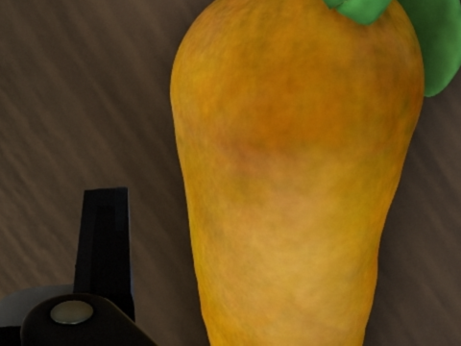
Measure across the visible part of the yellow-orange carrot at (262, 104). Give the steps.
Real size ≈ 4.1 cm
Opposite edges: (172, 74), (406, 154)
Size in the image = sqrt((406 - 172)^2 + (154 - 74)^2) = 247 px
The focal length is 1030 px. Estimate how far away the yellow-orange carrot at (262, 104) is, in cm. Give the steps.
Distance from the camera = focal length * real size / size in the image = 1030 * 4.1 / 247 = 17.1 cm
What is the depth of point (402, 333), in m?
0.219
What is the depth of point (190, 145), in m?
0.172
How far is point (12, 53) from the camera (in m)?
0.195
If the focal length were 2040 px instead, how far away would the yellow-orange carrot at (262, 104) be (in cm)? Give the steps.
Distance from the camera = focal length * real size / size in the image = 2040 * 4.1 / 247 = 33.9 cm
